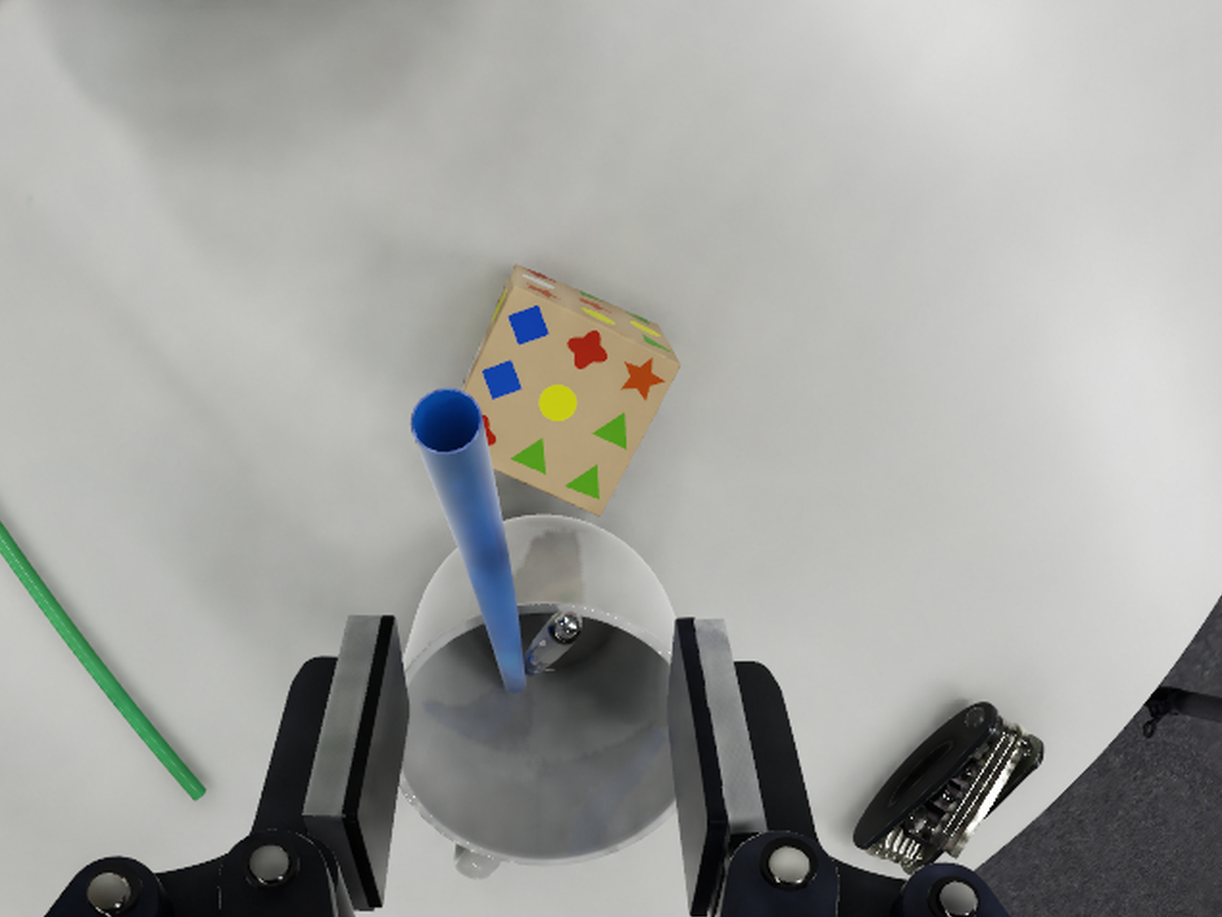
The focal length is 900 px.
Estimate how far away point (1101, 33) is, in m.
0.260
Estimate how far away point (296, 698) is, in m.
0.117
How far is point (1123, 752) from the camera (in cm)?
128.6
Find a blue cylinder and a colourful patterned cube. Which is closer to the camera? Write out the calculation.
Blue cylinder: at (460, 431), depth ≈ 11.2 cm
Colourful patterned cube: at (544, 343), depth ≈ 25.2 cm
Comparison: 11.2 < 25.2
Closer: blue cylinder
